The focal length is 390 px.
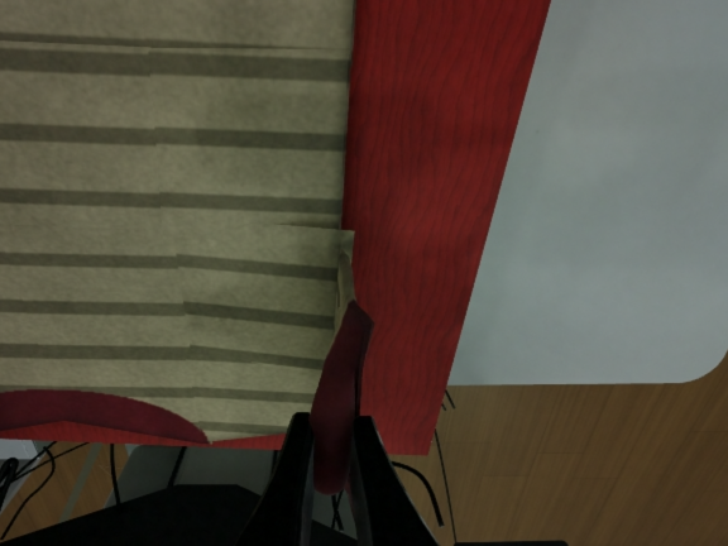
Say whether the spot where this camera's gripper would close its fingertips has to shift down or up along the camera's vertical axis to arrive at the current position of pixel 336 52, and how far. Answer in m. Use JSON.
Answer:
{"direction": "up", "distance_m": 0.134}

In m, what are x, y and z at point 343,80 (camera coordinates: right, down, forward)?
(-0.009, -0.073, 0.146)

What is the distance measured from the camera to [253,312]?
0.599 ft

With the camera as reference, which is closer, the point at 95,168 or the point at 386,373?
the point at 95,168

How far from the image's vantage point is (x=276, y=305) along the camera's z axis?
0.180 meters

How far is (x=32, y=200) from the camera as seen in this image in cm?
15.2

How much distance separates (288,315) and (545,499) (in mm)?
1935

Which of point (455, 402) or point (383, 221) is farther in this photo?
point (455, 402)

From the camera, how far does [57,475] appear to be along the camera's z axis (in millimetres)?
1384

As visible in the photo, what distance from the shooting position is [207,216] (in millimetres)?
162

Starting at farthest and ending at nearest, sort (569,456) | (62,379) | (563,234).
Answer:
(569,456), (563,234), (62,379)

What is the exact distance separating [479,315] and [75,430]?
299mm

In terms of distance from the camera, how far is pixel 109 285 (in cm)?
17.3

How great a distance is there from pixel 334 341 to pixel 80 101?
13.4 centimetres

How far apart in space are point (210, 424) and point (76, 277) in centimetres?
10.8

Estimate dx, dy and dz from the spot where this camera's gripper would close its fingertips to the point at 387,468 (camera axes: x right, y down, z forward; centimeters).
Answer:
(1.6, -0.2, -2.4)

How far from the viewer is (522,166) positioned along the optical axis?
0.925ft

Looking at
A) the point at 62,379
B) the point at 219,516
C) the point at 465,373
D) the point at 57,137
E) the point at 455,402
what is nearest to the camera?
the point at 57,137

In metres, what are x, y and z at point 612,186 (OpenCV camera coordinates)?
(0.174, -0.062, 0.296)

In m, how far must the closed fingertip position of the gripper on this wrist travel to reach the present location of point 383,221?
0.096

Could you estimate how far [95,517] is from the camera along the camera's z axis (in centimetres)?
42.1

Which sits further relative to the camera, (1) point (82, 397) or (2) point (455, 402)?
(2) point (455, 402)

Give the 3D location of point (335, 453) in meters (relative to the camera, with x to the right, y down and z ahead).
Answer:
(-0.009, 0.052, 0.111)

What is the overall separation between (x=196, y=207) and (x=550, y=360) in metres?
0.328

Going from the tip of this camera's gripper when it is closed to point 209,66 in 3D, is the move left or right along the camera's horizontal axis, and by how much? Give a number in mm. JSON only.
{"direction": "left", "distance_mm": 48}

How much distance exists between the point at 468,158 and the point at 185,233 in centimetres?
12.8

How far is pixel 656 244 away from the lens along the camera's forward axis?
1.054ft
